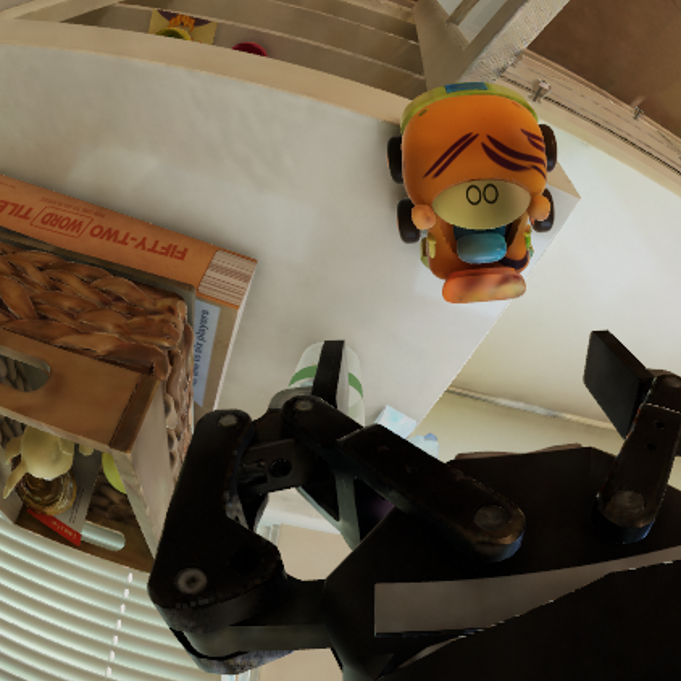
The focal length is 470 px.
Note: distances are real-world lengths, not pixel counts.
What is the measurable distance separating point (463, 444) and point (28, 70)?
0.704m

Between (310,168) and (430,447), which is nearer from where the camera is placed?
(310,168)

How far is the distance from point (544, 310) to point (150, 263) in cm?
52.4

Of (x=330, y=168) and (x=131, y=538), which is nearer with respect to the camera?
(x=330, y=168)

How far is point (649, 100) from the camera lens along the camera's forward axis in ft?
3.453

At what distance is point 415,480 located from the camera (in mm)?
81

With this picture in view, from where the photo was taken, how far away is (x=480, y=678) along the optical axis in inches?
1.38

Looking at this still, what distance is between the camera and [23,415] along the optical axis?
19.2cm

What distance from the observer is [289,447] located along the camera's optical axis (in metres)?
0.112

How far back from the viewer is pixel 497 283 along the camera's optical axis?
0.255 m

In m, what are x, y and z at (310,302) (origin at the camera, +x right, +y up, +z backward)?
(-0.024, 0.030, -0.367)

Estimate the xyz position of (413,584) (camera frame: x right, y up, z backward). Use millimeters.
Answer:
(11, -38, -65)

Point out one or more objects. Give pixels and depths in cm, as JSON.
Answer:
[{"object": "pale yellow toy animal", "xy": [41, 446], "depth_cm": 32.2}, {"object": "orange toy car", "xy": [457, 131], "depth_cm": 20.6}]

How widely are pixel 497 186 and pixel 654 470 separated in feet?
0.572

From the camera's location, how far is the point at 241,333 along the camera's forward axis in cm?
40.2

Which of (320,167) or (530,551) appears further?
(320,167)

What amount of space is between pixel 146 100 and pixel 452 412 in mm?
624

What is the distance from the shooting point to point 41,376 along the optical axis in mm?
375
